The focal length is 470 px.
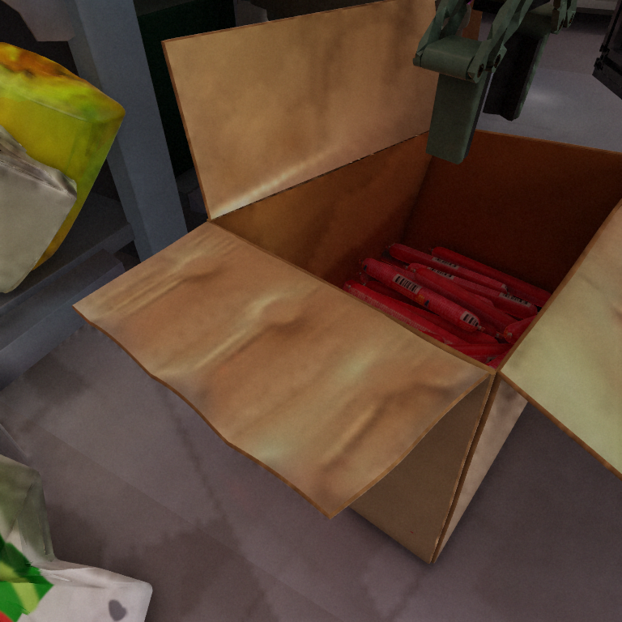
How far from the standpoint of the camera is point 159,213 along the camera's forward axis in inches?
21.22

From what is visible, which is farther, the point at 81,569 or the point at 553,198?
the point at 553,198

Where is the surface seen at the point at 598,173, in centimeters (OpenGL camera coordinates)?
(24.8, 11.8, -40.6)

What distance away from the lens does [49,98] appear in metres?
0.370

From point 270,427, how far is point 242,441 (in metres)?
0.014

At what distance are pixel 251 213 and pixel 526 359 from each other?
0.221 m

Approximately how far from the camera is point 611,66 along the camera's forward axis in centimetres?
63.1

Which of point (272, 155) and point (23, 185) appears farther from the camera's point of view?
point (23, 185)

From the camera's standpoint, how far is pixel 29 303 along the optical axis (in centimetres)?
44.4

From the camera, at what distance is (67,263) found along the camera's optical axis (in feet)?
1.588

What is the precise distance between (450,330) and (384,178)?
0.532 ft

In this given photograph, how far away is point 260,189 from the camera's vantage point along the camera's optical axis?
1.148 feet

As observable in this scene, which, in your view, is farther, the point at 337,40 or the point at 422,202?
the point at 422,202

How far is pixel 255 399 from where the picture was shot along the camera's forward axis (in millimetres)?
219

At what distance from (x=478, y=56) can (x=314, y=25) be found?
0.151 m

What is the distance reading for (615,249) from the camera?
0.972 feet

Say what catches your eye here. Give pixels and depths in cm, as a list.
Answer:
- red sausage [457,294]: 45.6 cm

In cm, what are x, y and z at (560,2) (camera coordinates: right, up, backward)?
(14.0, 17.3, -26.3)
